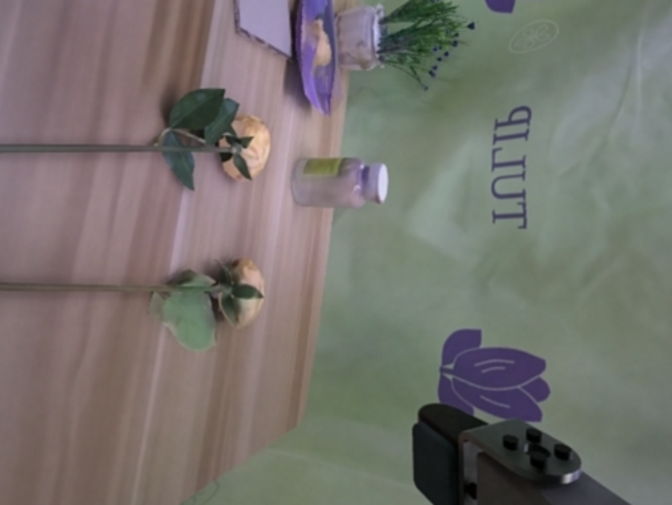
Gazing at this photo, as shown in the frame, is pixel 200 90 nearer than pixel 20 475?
No

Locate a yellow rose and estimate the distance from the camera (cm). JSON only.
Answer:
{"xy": [236, 139], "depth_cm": 35.3}

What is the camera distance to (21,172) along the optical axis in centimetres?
20.7

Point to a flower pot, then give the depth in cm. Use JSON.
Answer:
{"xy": [359, 41], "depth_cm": 58.2}

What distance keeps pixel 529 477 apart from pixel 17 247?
0.835ft

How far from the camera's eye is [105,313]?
0.266 metres

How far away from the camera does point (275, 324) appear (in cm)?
50.2

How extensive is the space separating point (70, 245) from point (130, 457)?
173mm

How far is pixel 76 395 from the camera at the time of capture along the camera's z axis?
252 millimetres

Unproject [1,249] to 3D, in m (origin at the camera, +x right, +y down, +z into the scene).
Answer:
(-0.180, -0.002, 0.202)

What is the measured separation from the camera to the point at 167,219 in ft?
1.023

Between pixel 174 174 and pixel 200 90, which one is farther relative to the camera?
pixel 174 174

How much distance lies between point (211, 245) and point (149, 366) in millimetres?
117

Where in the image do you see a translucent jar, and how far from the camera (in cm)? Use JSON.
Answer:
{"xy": [305, 186], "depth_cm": 49.6}

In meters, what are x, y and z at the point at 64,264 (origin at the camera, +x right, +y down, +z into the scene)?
(-0.169, 0.007, 0.235)

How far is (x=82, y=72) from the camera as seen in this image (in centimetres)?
23.2

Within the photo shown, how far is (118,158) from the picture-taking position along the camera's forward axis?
26.3cm

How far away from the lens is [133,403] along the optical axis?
0.977 feet

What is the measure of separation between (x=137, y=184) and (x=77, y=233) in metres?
0.057

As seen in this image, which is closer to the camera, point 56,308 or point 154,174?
point 56,308
